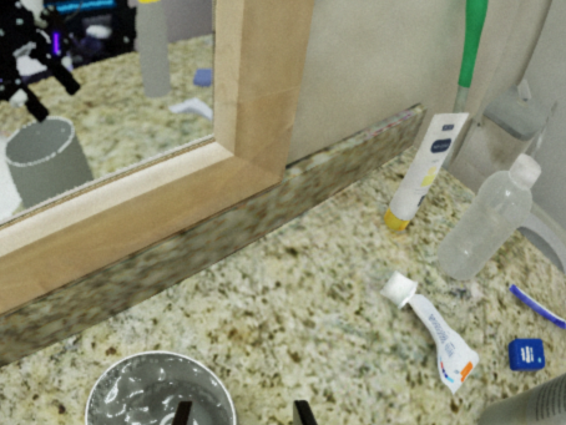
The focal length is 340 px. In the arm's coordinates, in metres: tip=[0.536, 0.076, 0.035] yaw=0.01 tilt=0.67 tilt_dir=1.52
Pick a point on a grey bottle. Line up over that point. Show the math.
Grey bottle: at (542, 406)
Spot straight below the gripper: (238, 422)
Error right in the image ≈ 0.230 m
Error up in the image ≈ -0.038 m (measured parallel to the ground, though from here the point appears above the landing spot)
Image right, in the arm's axes = (cos(yaw), sin(yaw)) = (cos(0.01), sin(0.01)) = (1.000, 0.010)
Image up, in the arm's axes = (-sin(yaw), cos(yaw)) = (-0.010, 1.000)
Move = error right × image right + error up × image up = 0.230 × (1.000, 0.010) + (-0.038) × (-0.010, 1.000) = (0.230, -0.036) m
Target = tip + move = (0.536, 0.076) + (0.230, -0.036) = (0.766, 0.040) m
Length of the move = √(0.230² + (-0.036)²) = 0.233 m
Lined up before the move (within 0.02 m)? 0.233 ≥ 0.02, so no
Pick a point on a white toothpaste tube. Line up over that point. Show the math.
White toothpaste tube: at (460, 355)
Spot straight below the gripper: (238, 422)
Error right in the image ≈ 0.226 m
Error up in the image ≈ 0.043 m
Image right, in the arm's axes = (cos(yaw), sin(yaw)) = (cos(0.01), sin(0.01)) = (1.000, 0.010)
Image up, in the arm's axes = (-sin(yaw), cos(yaw)) = (-0.010, 1.000)
Move = error right × image right + error up × image up = 0.226 × (1.000, 0.010) + 0.043 × (-0.010, 1.000) = (0.226, 0.045) m
Target = tip + move = (0.536, 0.076) + (0.226, 0.045) = (0.762, 0.121) m
Length of the move = √(0.226² + 0.045²) = 0.230 m
Lined up before the move (within 0.02 m)? 0.230 ≥ 0.02, so no
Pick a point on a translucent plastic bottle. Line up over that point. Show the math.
Translucent plastic bottle: at (488, 212)
Spot straight below the gripper: (238, 422)
Error right in the image ≈ 0.238 m
Error up in the image ≈ 0.149 m
Image right, in the arm's axes = (cos(yaw), sin(yaw)) = (cos(0.01), sin(0.01)) = (1.000, 0.010)
Image up, in the arm's axes = (-sin(yaw), cos(yaw)) = (-0.010, 1.000)
Move = error right × image right + error up × image up = 0.238 × (1.000, 0.010) + 0.149 × (-0.010, 1.000) = (0.237, 0.151) m
Target = tip + move = (0.536, 0.076) + (0.237, 0.151) = (0.773, 0.227) m
Length of the move = √(0.237² + 0.151²) = 0.281 m
Lined up before the move (within 0.02 m)? 0.281 ≥ 0.02, so no
